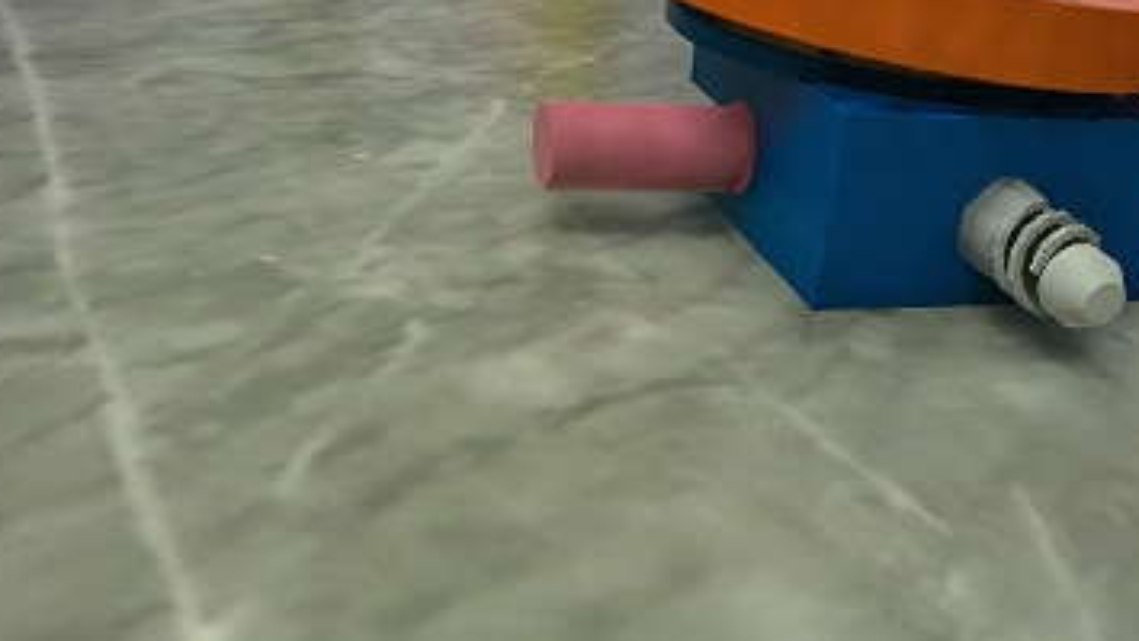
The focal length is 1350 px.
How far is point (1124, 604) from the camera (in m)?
0.14
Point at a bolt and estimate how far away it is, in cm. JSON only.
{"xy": [1050, 251], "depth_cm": 18.6}
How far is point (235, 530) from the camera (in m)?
0.13
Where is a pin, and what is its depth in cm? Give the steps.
Position in the image: (672, 129)
Edges: (533, 145), (746, 145)
Apparent size = 746 - 533 = 213 px
Actual size ≈ 3.4 cm
Distance from the camera = focal length * actual size / apparent size = 1350 * 3.4 / 213 = 21.5 cm
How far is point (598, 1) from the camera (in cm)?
36.6
